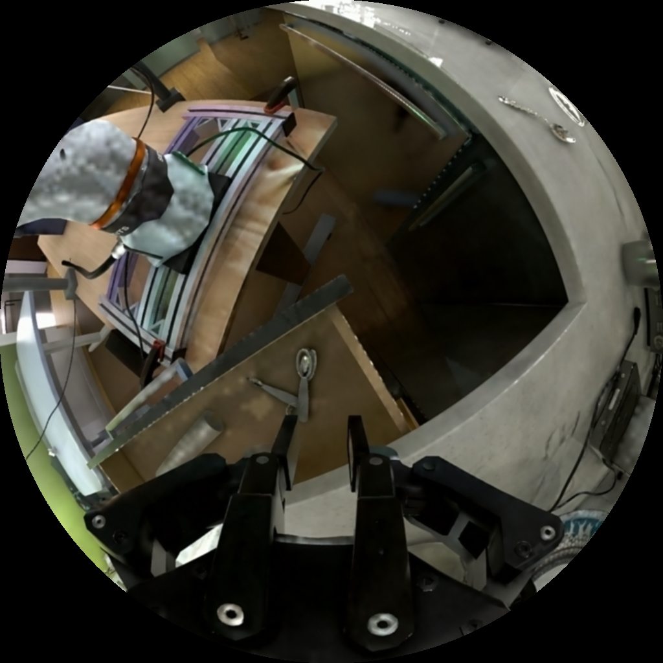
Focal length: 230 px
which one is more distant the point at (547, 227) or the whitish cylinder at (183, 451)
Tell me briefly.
Farther: the whitish cylinder at (183, 451)
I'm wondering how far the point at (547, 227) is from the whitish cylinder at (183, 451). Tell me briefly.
Somewhere around 701 mm.
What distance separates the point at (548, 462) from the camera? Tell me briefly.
Looks like 189 mm.
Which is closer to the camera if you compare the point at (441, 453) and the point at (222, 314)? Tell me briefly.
The point at (441, 453) is closest.
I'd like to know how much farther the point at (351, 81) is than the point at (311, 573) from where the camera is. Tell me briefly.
Just about 247 mm.
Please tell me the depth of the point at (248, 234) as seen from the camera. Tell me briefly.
About 336 mm from the camera.
